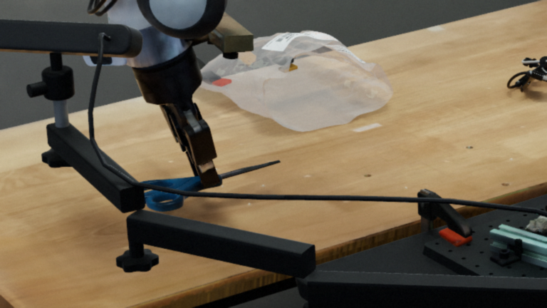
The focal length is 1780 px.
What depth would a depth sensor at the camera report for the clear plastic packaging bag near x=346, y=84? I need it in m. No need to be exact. The clear plastic packaging bag near x=346, y=84 sits about 2.6 metres away.
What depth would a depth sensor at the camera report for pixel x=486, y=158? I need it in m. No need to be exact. Pixel x=486, y=158 sits about 2.3 metres away.
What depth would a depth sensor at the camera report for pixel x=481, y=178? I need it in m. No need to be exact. Pixel x=481, y=178 sits about 2.2 metres away.
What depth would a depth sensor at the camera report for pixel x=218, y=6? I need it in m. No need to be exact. Pixel x=218, y=6 sits about 1.9 metres away.
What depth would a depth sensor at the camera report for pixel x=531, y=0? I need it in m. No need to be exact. Pixel x=531, y=0 sits about 3.2 metres away.
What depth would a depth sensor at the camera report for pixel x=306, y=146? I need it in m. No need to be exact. Pixel x=306, y=146 sits about 2.4 metres away.
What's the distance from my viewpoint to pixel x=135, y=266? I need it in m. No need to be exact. Depth: 1.6 metres.
